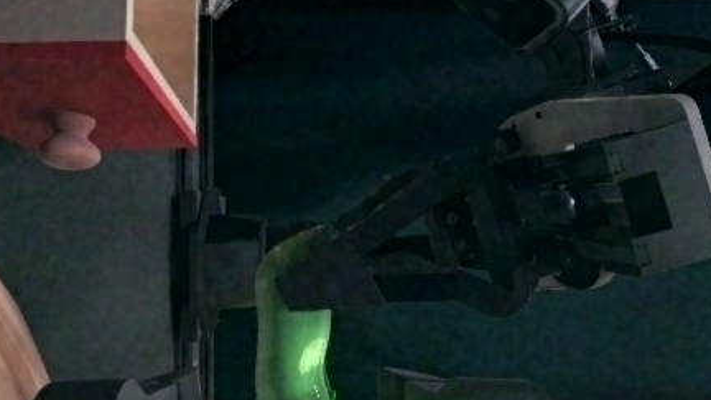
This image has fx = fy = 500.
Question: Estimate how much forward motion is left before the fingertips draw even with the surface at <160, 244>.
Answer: about 383 millimeters

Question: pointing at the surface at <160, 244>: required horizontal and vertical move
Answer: left: 143 millimeters, then up: 37 millimeters

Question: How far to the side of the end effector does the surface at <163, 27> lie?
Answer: left: 67 millimeters

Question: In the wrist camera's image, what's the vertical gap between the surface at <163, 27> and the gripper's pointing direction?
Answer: up: 167 millimeters

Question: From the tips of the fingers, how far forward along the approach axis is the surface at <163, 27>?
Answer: about 75 millimeters

